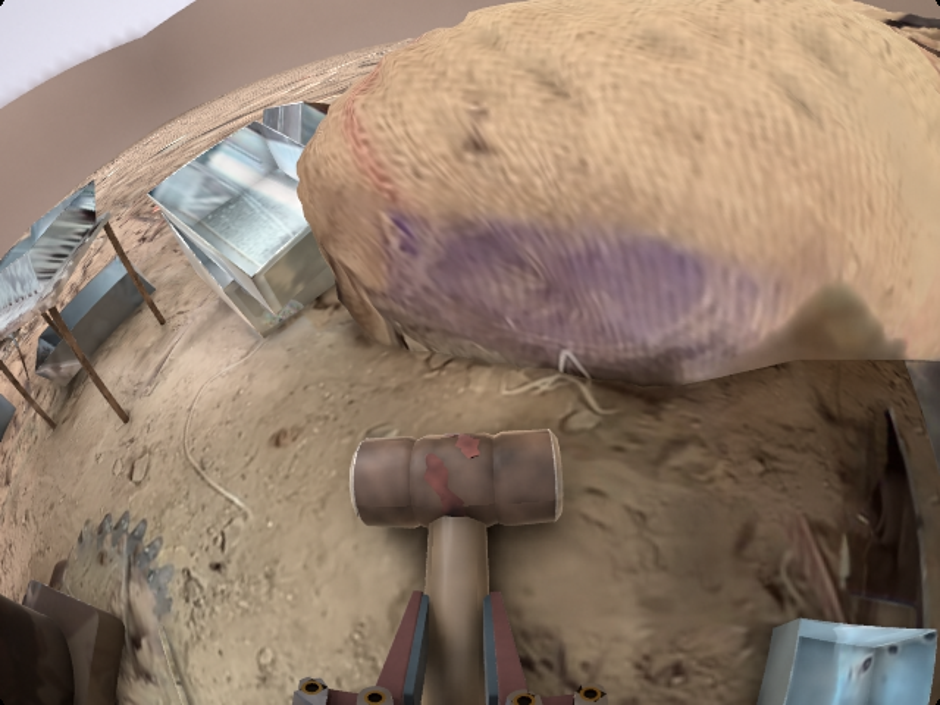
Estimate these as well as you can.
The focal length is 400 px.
To have my jaws aim straight at the silver box seen at [68, 226], which way in my camera view: up or down?

Up

teleop check: sideways distance from claw to the silver box seen at [68, 226]? Report lengths in cm.

Left by 33.8cm

Is the silver box seen at [68, 226] beyond where the jaws end up after a 10cm advance along their pointing direction? Yes or no?

No

